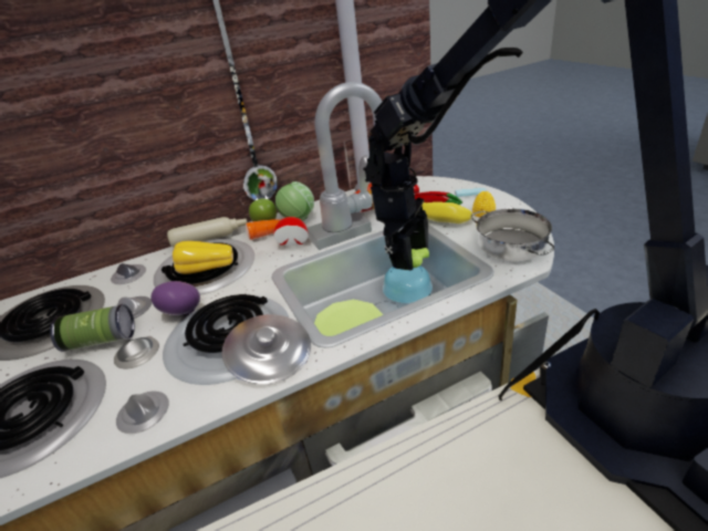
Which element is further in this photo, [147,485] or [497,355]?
[497,355]

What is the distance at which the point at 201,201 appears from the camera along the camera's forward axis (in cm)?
74.2

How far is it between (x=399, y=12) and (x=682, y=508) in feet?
2.457

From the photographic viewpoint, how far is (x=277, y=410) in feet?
1.579

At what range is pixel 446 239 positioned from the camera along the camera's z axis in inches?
25.95

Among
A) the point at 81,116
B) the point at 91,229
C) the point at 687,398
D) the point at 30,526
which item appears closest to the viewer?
the point at 687,398

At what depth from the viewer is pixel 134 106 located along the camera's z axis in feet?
2.087

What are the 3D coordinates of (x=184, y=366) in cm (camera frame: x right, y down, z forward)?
(-18.9, 11.3, 49.6)

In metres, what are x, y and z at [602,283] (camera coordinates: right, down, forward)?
(0.738, 0.054, 1.322)

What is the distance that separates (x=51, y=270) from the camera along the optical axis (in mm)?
687

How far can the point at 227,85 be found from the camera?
26.68 inches

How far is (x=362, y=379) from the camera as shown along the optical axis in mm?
520

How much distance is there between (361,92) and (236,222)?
0.299 m

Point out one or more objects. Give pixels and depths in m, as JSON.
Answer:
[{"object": "cream bottle", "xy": [190, 233], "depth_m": 0.723}, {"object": "silver pan", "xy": [499, 236], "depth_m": 0.650}, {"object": "hanging ladle", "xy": [263, 176], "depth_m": 0.765}, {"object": "green can", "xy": [66, 340], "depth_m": 0.527}, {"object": "orange carrot", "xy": [252, 227], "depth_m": 0.716}, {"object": "silver pot lid", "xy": [258, 346], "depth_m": 0.485}]

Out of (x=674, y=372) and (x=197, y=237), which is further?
(x=197, y=237)

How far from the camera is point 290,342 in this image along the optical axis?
494 millimetres

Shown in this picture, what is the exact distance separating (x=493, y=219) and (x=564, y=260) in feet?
3.011

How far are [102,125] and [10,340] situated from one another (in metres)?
0.311
